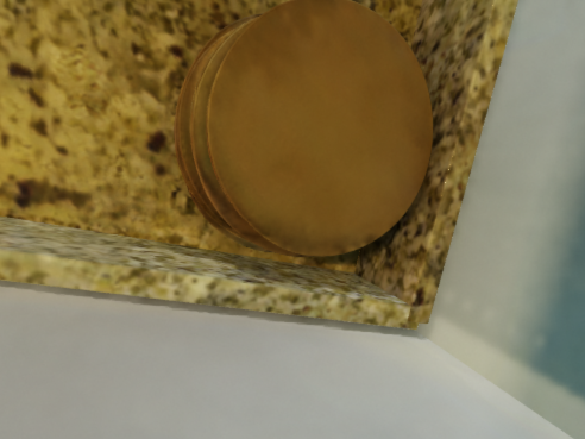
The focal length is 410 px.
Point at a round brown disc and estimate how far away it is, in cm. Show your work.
Position in the image: (344, 119)
Opposite edges: (236, 40), (406, 211)
Size in the image = sqrt((406 - 236)^2 + (211 - 40)^2) = 241 px
Real size ≈ 17.5 cm
Depth = focal length * real size / size in the image = 410 * 17.5 / 241 = 29.8 cm
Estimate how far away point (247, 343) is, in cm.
24.1
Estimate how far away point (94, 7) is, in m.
0.311
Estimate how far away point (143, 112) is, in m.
0.334
